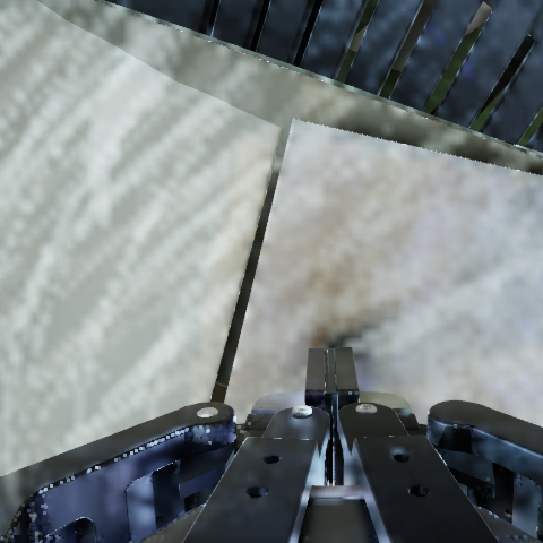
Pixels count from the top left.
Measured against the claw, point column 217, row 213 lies left.
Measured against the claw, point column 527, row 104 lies right.
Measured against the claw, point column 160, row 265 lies left.
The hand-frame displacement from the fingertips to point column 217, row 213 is 4 cm left, 5 cm up and 2 cm forward.
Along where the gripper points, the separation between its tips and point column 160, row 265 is 2 cm.
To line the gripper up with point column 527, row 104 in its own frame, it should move 10 cm right and 11 cm up.
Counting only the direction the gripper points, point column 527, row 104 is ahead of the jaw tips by 11 cm.
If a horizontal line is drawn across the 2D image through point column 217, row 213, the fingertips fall below it.
